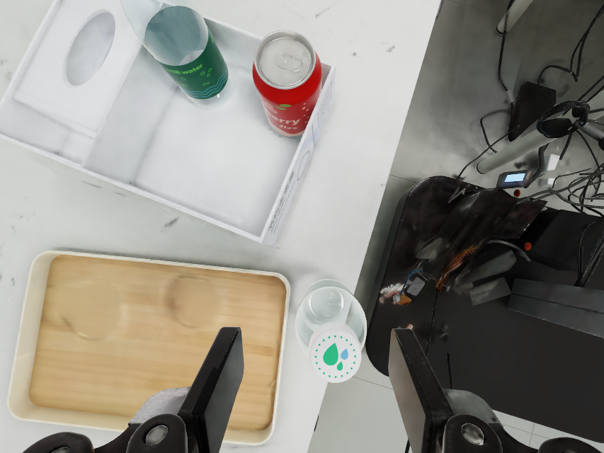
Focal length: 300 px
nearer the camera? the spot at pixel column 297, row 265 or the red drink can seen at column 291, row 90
The red drink can seen at column 291, row 90.

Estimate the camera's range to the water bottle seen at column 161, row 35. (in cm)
Roughly 25.9 centimetres.

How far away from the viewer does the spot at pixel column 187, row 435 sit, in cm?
Roughly 7.6 centimetres.

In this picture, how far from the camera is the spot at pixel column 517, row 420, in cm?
Roughly 82.4 centimetres.

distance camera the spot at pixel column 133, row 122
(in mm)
Roughly 350 millimetres.

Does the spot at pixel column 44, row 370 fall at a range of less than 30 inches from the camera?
Yep.

